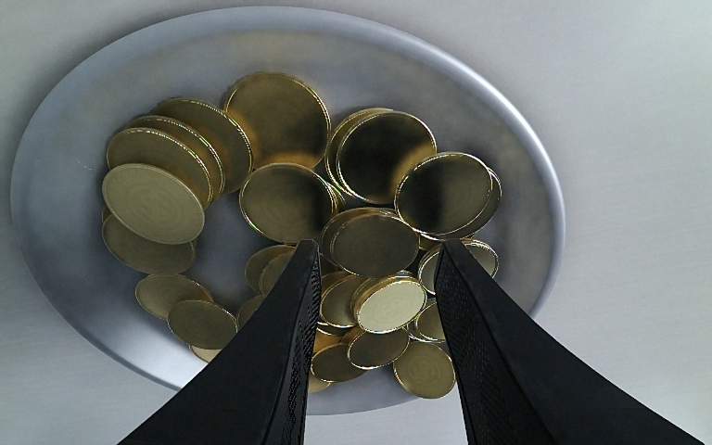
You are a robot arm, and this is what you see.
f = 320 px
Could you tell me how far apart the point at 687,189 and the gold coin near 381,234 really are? approx 0.122 m
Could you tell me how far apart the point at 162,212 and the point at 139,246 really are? approx 0.025 m
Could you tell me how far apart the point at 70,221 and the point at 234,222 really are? approx 0.056 m
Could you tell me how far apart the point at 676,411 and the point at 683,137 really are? approx 0.251 m
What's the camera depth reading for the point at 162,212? 0.112 m from the camera.
